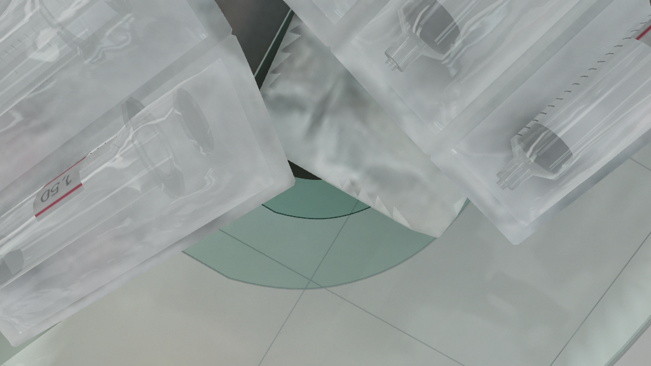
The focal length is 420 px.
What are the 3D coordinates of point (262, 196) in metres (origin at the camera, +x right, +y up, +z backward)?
(-0.024, -0.005, -0.162)

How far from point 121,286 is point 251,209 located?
2.48 inches

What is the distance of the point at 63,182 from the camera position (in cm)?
14.1

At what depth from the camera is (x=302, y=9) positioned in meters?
0.150

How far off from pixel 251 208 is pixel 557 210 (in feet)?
0.370

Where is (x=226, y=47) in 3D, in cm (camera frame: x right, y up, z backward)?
(-3.6, 4.9, -15.3)

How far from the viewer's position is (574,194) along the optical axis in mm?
152

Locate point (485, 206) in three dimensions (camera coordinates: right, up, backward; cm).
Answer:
(5.9, -0.9, -15.6)

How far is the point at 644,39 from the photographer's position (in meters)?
0.124

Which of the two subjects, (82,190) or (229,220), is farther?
(229,220)

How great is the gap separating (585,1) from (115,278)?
20.2 cm

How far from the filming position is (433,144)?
155 mm

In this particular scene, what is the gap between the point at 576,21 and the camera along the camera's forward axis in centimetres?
14.6

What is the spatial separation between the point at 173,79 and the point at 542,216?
0.144 meters

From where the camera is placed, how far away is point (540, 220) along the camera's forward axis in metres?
0.155

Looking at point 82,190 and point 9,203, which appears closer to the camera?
point 82,190

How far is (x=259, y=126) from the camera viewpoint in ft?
0.515

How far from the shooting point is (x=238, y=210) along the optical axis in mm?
163

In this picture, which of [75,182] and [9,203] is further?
[9,203]

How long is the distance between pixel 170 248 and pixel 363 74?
0.100 m

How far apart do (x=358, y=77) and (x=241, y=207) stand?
0.066m
